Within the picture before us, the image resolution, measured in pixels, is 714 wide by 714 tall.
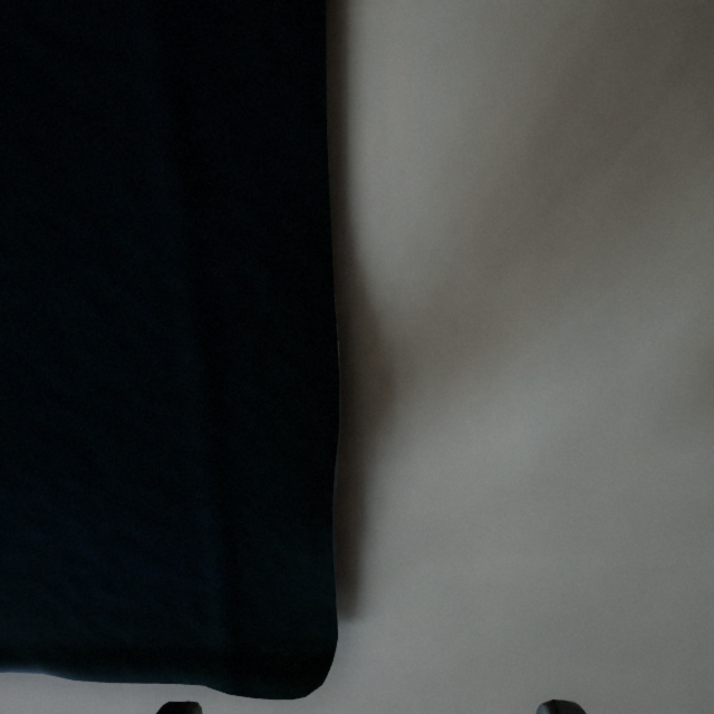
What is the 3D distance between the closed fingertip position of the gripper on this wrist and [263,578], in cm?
3.0

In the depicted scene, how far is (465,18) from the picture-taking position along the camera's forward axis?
3.32 inches

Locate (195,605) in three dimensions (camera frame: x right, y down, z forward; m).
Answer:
(-0.027, 0.041, 0.117)

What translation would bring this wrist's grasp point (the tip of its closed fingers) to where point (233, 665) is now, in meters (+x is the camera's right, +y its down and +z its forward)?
(-0.023, 0.001, 0.023)

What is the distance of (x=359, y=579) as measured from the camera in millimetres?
122

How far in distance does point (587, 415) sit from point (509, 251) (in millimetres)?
31

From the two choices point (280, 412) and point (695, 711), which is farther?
point (695, 711)

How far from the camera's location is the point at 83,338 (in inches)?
3.76

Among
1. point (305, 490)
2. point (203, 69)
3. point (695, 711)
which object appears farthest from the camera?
point (695, 711)

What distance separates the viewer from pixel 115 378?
0.323 feet

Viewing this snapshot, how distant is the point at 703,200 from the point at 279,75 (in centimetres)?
5.9

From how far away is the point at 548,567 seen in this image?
0.123 m

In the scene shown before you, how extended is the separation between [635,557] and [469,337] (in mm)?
54

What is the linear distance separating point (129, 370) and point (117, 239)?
1.9 cm

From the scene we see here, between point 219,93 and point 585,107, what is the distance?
0.151 ft

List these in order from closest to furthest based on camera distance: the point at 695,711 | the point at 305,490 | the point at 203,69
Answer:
the point at 203,69, the point at 305,490, the point at 695,711

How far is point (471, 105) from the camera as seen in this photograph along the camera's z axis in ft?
0.291

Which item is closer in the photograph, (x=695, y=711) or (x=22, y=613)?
(x=22, y=613)

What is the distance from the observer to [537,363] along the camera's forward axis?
0.346ft

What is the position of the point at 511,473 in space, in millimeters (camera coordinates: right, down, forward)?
(25, 19, 114)

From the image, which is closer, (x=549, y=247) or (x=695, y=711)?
(x=549, y=247)

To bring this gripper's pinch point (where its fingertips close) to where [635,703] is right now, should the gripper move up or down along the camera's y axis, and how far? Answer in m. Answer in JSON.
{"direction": "down", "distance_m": 0.018}

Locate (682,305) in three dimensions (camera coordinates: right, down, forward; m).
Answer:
(0.048, -0.008, 0.102)

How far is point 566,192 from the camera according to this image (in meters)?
0.094

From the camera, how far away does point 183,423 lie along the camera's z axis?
0.102 metres

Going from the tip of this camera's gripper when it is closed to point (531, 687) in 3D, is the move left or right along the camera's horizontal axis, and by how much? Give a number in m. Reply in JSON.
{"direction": "right", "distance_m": 0.032}
